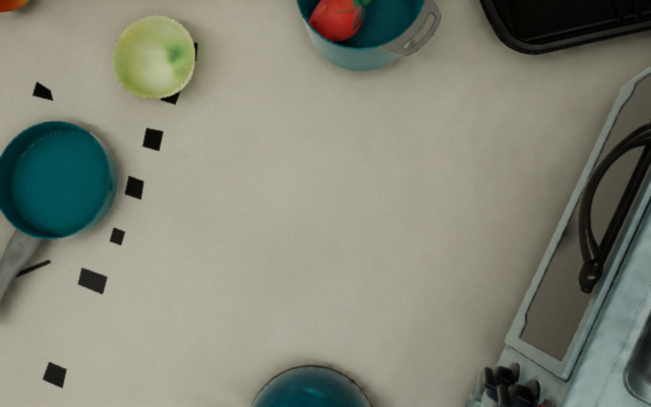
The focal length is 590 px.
**Question:** From where this photo was taken, how far away is the pale green bowl at (x=168, y=49)? Reply in plain English.
**Answer:** Measured from the camera, the pale green bowl at (x=168, y=49) is 59.0 centimetres away.

**Question:** From this vantage point, how far off is pixel (x=589, y=356)? Reply in plain English.
**Answer:** Pixel (x=589, y=356) appears at a camera distance of 34.8 centimetres.

**Question:** What's the depth of the teal frying pan at (x=69, y=179) in this frame? Reply in plain English.
**Answer:** Looking through the camera, the teal frying pan at (x=69, y=179) is about 58.7 centimetres away.

**Question:** which is deeper pixel (x=628, y=144) or pixel (x=363, y=305)
Reply in plain English.
**Answer:** Checking pixel (x=628, y=144) against pixel (x=363, y=305), the farther from the camera turns out to be pixel (x=363, y=305).

